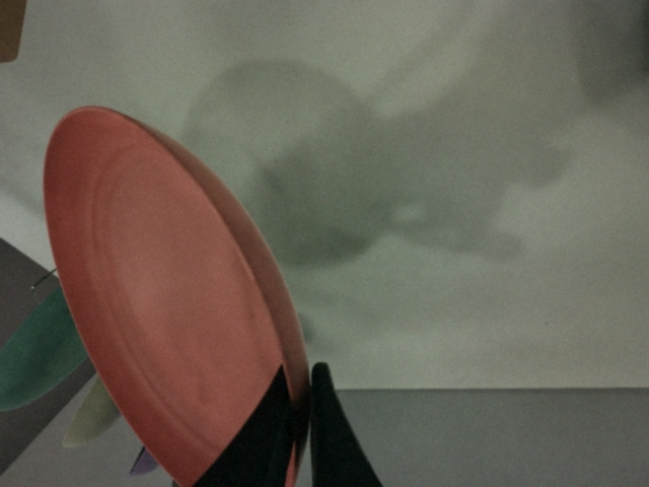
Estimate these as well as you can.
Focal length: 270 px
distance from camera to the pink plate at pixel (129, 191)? 6.0 inches
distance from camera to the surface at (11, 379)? 9.2 inches
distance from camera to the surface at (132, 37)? 7.8 inches
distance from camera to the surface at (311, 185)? 9.2 inches
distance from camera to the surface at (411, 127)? 7.2 inches
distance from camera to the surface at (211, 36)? 7.2 inches
